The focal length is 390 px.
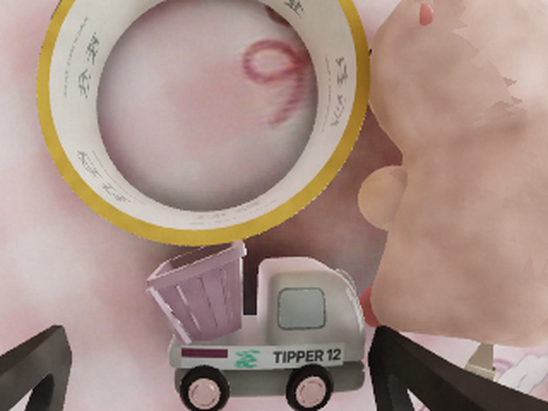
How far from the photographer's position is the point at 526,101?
6.7 cm

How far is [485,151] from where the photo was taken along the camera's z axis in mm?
73

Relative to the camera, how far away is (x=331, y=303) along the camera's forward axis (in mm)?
101

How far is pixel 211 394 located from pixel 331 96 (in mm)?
90

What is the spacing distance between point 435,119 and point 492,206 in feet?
0.073

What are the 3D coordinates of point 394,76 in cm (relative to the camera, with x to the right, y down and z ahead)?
(2.8, -2.9, 8.3)

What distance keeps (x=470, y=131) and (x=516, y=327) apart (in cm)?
4.4

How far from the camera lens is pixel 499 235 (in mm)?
69

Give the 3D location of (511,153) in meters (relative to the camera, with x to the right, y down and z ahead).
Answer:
(0.049, -0.009, 0.069)

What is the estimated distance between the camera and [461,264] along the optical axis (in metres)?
0.075

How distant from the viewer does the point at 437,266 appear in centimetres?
8.1

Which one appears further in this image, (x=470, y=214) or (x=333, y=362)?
(x=333, y=362)

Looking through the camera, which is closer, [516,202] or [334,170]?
[516,202]

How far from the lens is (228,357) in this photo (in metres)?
0.097

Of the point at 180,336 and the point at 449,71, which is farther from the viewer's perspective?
the point at 180,336

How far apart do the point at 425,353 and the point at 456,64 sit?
0.066 meters

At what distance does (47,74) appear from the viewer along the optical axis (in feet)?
0.262

